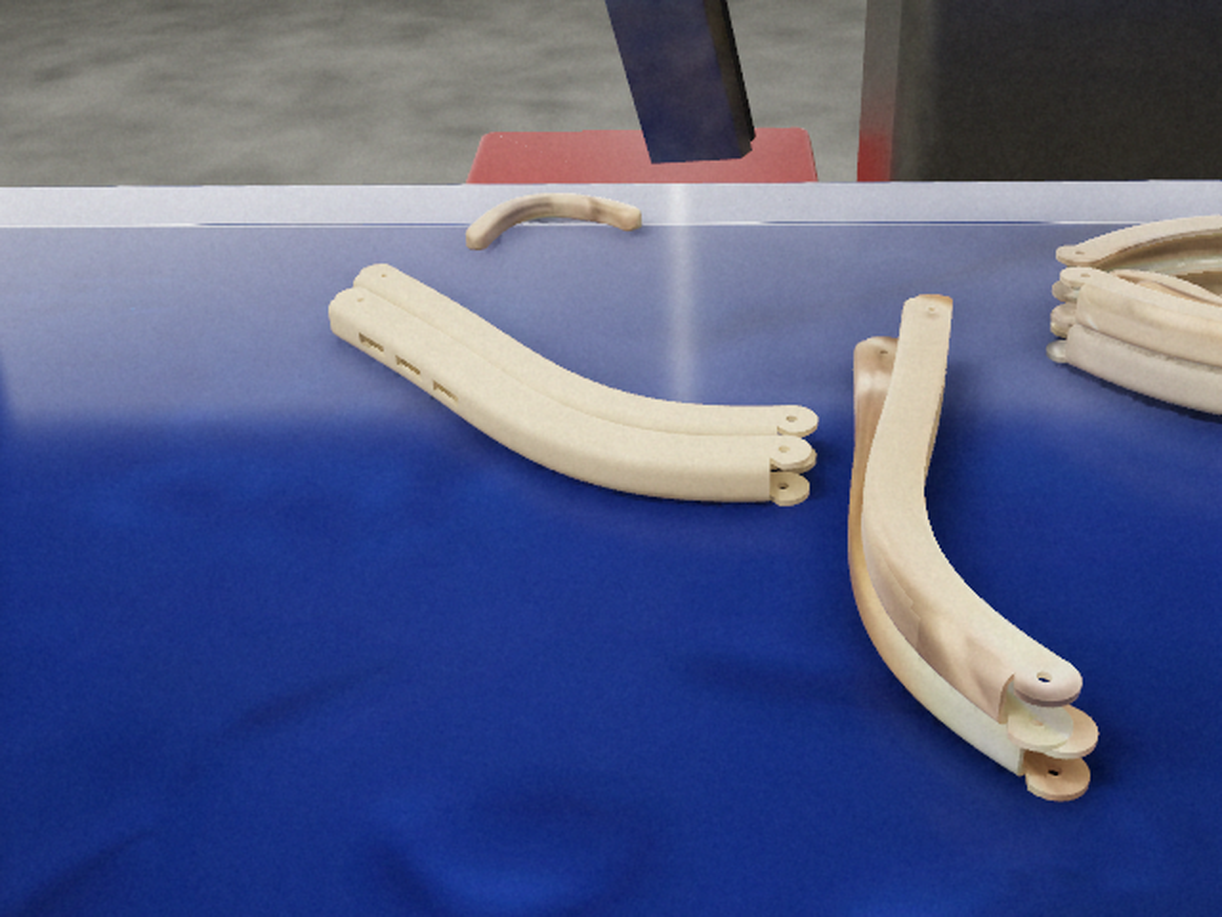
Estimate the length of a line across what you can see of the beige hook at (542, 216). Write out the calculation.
Real span ≈ 4.3 cm
Edges: (469, 226), (629, 206)
Span in the image = √((629 − 469)² + (226 − 206)²) = 161 px
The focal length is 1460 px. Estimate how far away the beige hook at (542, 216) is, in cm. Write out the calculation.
Distance from the camera = focal length × real span / span in the image = 1460 × 4.3 / 161 = 39.0 cm
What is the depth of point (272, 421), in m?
0.32
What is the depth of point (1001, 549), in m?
0.27
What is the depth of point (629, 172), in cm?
123.0
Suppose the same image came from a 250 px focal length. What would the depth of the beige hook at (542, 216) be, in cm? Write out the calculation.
Distance from the camera = focal length × real span / span in the image = 250 × 4.3 / 161 = 6.7 cm
